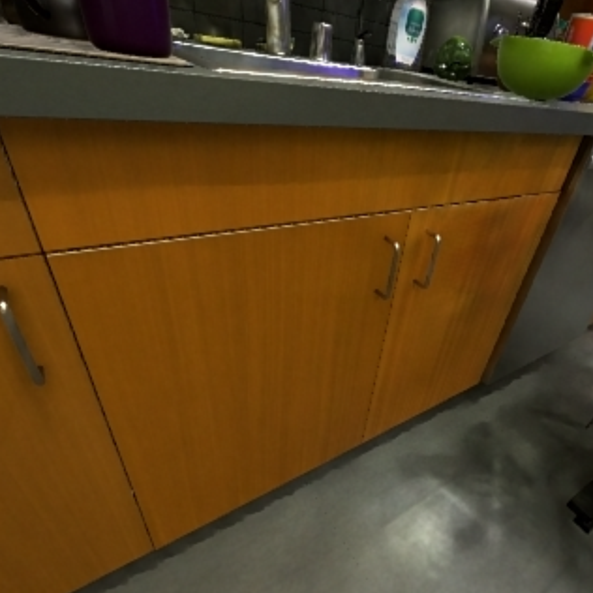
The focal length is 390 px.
Find the distance between the dishwasher door @ x=588, y=220 and the camera. No need to be exact.
=> 0.86 m
Find the distance between pixel x=331, y=577 and the camera. No need to be exact.
=> 0.76 m
Find the distance between the green bowl @ x=539, y=68 and the camera. No need to be exact.
=> 0.67 m
Find the distance between the cabinet door @ x=273, y=385 and the camera. No need to be exact.
=> 0.65 m
Find the distance between pixel x=473, y=408 and the camera. No need to be exact.
=> 1.15 m
Find the distance between pixel x=299, y=29 and the camera. No need to be exact.
=> 0.97 m
At what distance from the camera does pixel x=166, y=201 appear? No need to be exact.
=> 0.44 m
